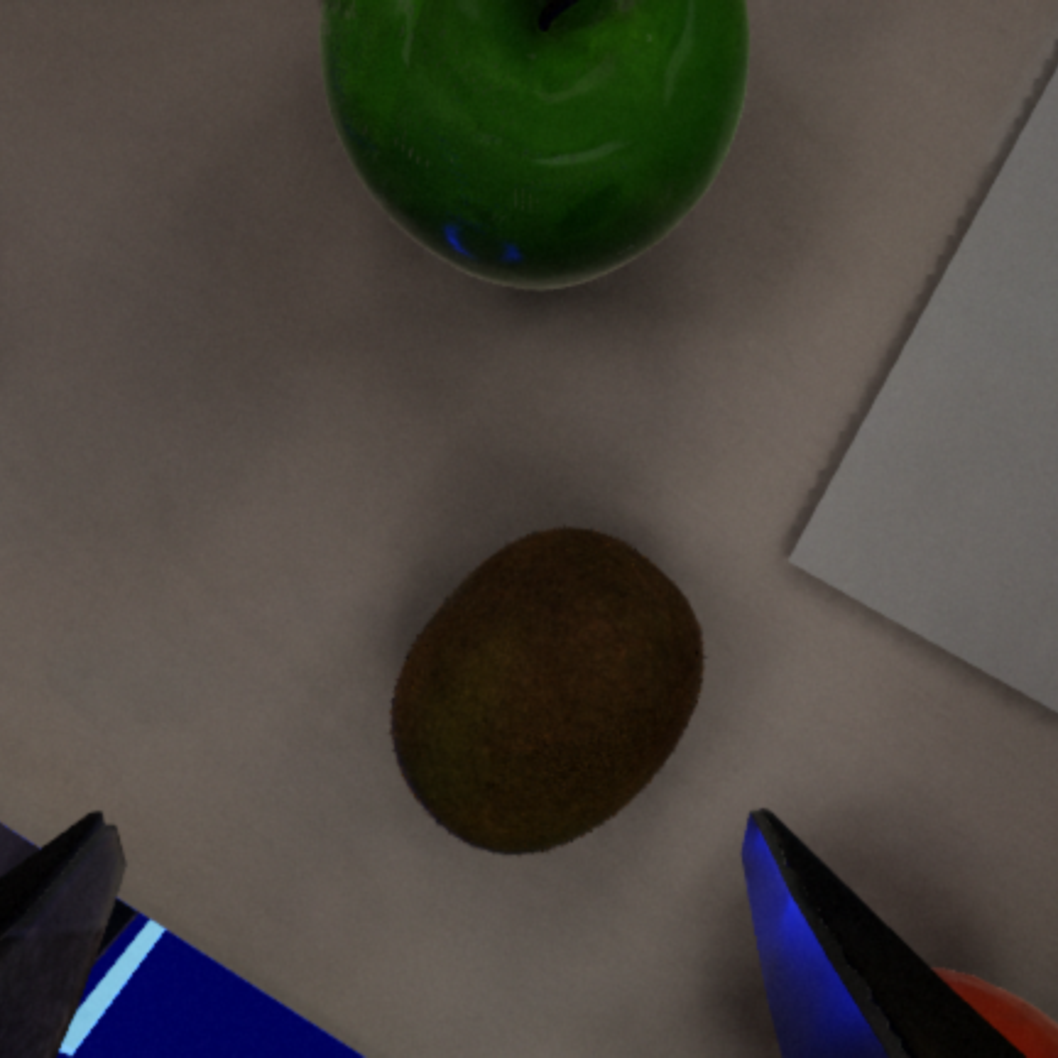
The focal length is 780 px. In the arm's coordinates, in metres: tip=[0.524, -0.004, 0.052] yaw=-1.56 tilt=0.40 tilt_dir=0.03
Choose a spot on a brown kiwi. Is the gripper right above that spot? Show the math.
Brown kiwi: pixel (486, 699)
Where the gripper would land: (443, 721)
Offset right in the image: about 0.008 m
Offset up in the image: about 0.005 m
Image right, in the arm's axes = (cos(yaw), sin(yaw)) = (cos(-1.56), sin(-1.56)) = (0.011, -1.000)
Image up, in the arm's axes = (-sin(yaw), cos(yaw)) = (1.000, 0.011)
Move = offset right * image right + offset up * image up = 0.008 * (0.011, -1.000) + 0.005 * (1.000, 0.011) = (0.005, -0.008) m
Target = tip + move = (0.524, -0.004) + (0.005, -0.008) = (0.529, -0.012) m
Distance to move = sqrt(0.005^2 + (-0.008)^2) = 0.009 m
Lined up (within 0.02 m)? 0.009 < 0.02, so yes
